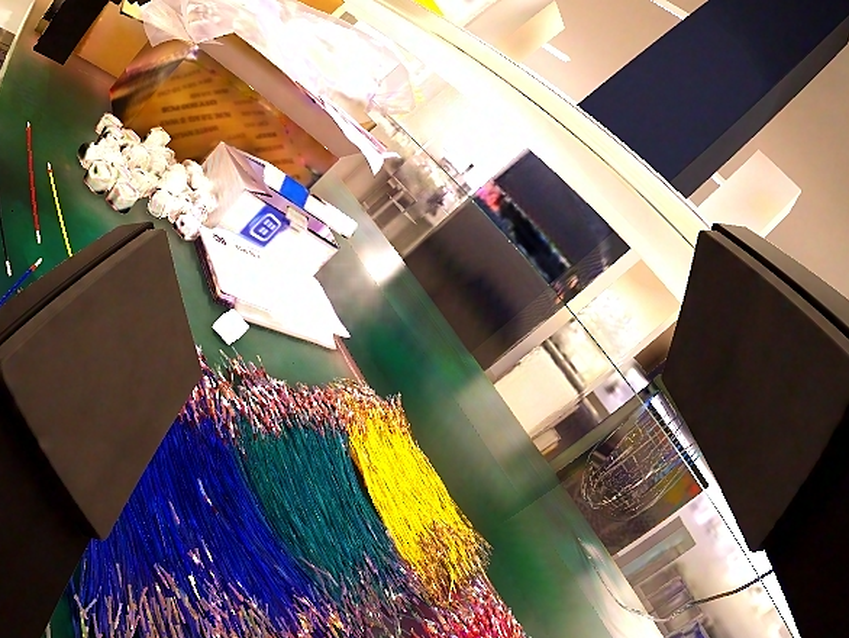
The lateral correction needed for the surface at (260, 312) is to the left.
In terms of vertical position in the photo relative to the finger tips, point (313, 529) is further down.
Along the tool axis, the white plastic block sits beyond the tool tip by 28.6 centimetres.
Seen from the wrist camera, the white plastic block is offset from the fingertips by 18.5 centimetres left.
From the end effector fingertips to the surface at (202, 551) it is 23.9 centimetres.
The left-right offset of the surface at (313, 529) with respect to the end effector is 7.7 centimetres left.
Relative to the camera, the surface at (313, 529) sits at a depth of 32.5 centimetres.
